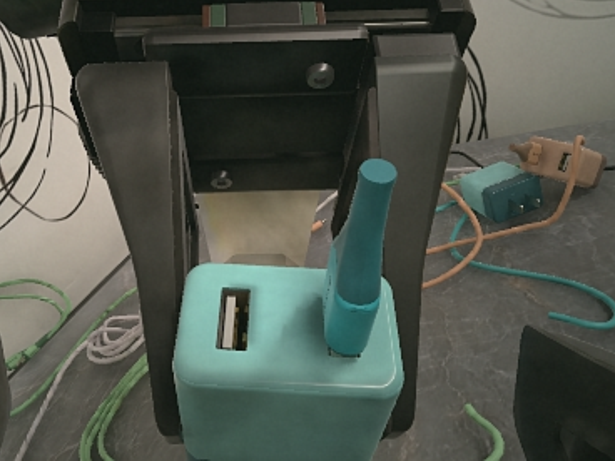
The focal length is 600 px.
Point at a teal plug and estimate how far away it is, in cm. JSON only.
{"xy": [263, 343], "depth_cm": 10.5}
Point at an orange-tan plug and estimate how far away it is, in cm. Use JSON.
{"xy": [537, 159], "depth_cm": 42.5}
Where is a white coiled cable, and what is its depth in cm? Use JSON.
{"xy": [136, 333], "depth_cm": 43.9}
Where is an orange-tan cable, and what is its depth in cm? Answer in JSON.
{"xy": [455, 196], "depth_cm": 39.0}
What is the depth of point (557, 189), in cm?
45.7
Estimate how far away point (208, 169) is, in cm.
18.0
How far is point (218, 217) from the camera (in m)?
0.220
